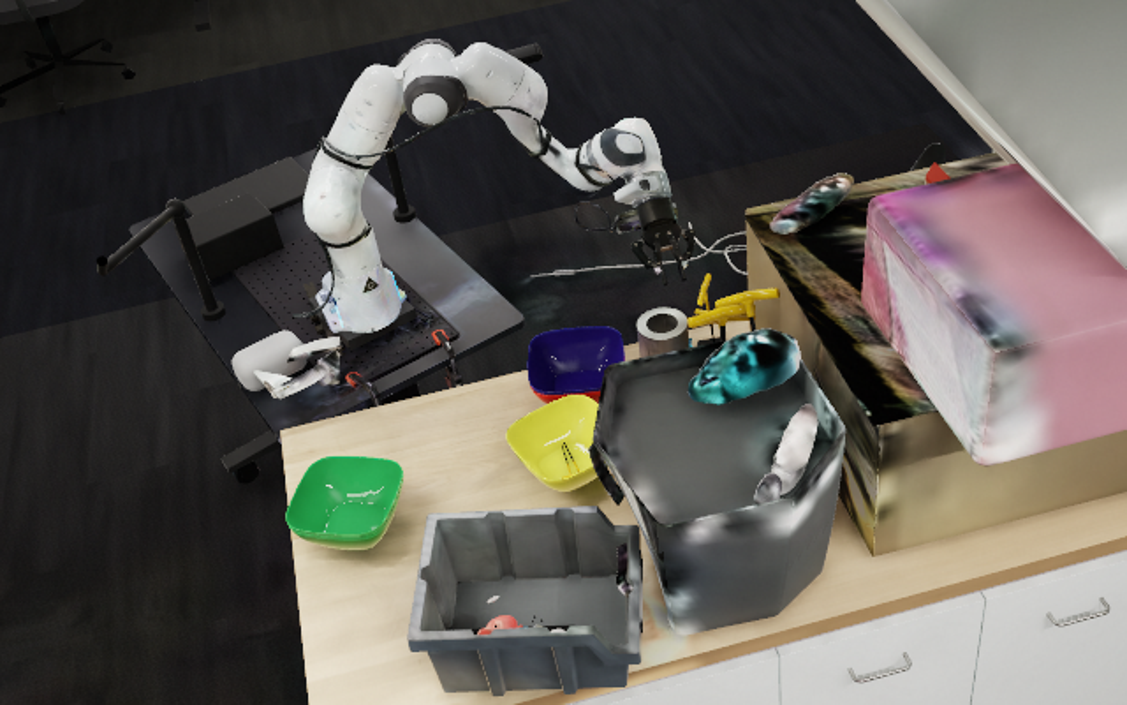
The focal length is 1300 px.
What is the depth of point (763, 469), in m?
2.095
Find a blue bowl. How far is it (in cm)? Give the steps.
Location: (569, 367)
Endpoints: (526, 365), (625, 356)
Size in pixels = √((625 - 526)² + (365 - 356)²) = 99 px
True size ≈ 20.0 cm
Distance = focal length · true size / size in pixels = 1300 · 20.0 / 99 = 262.6 cm
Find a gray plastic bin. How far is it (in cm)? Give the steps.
Location: (522, 552)
Endpoints: (412, 604), (642, 598)
Size in pixels = √((642 - 412)² + (604 - 598)²) = 230 px
True size ≈ 37.0 cm
Distance = focal length · true size / size in pixels = 1300 · 37.0 / 230 = 209.1 cm
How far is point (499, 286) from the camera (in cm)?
447.3
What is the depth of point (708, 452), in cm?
213.9
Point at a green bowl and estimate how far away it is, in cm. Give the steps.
Location: (368, 487)
Endpoints: (292, 497), (396, 497)
Size in pixels = 396 - 292 = 104 px
True size ≈ 19.2 cm
Distance = focal length · true size / size in pixels = 1300 · 19.2 / 104 = 240.0 cm
